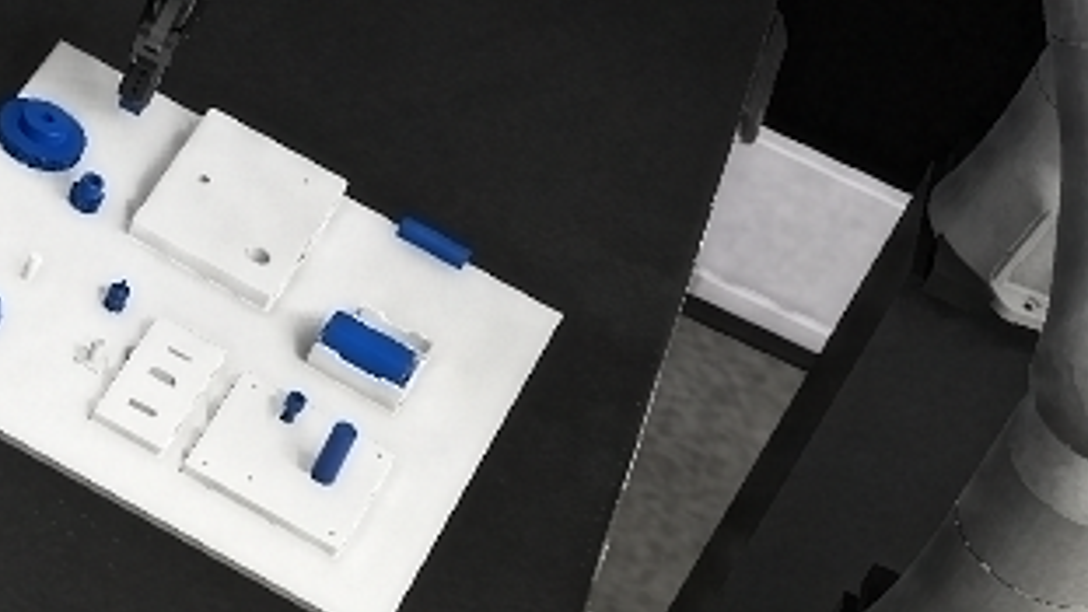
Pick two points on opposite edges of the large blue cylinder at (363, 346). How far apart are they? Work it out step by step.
Actual size ≈ 6.0 cm
Edges: (329, 328), (412, 373)
Size in pixels = sqrt((412 - 329)^2 + (373 - 328)^2) = 94 px
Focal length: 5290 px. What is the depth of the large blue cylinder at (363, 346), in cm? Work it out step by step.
Distance = focal length * actual size / size in pixels = 5290 * 6.0 / 94 = 337.7 cm
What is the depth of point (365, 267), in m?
3.486
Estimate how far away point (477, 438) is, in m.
3.393
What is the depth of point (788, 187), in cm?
484.0
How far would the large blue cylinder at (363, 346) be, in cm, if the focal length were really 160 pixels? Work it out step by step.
Distance = focal length * actual size / size in pixels = 160 * 6.0 / 94 = 10.2 cm
